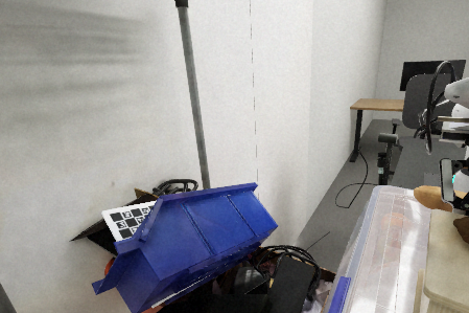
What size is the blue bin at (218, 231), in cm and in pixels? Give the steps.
Real span: about 35.0 cm
Opposite edges: (94, 289), (256, 197)
Apparent span = sqrt((256 - 94)^2 + (289 - 197)^2) = 186 px
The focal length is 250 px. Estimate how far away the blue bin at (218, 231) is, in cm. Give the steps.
Distance = focal length * real span / apparent span = 250 * 35.0 / 186 = 47.0 cm
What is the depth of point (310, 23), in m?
1.561
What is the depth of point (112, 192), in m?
0.611
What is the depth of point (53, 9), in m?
0.463
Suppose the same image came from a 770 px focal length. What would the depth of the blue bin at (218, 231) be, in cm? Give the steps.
Distance = focal length * real span / apparent span = 770 * 35.0 / 186 = 144.9 cm
